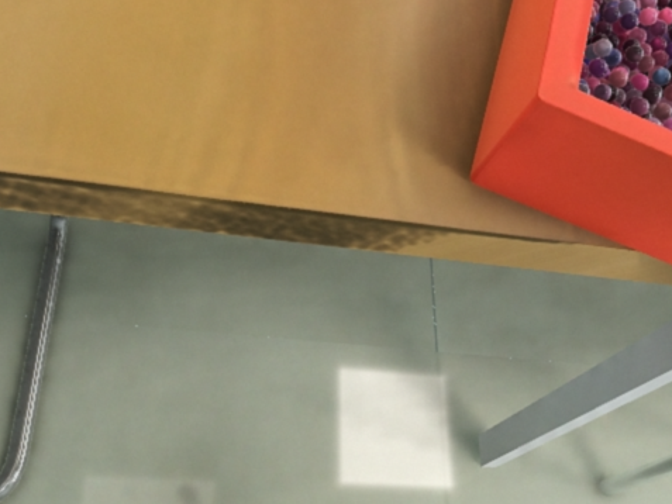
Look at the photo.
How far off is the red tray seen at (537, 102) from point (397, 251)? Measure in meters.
0.082 m
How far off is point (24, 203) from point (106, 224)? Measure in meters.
0.798 m
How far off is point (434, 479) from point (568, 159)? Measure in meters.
0.805 m
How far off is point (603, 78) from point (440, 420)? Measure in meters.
0.773 m
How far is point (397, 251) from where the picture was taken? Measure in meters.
0.310 m
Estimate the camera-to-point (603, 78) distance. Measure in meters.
0.336 m
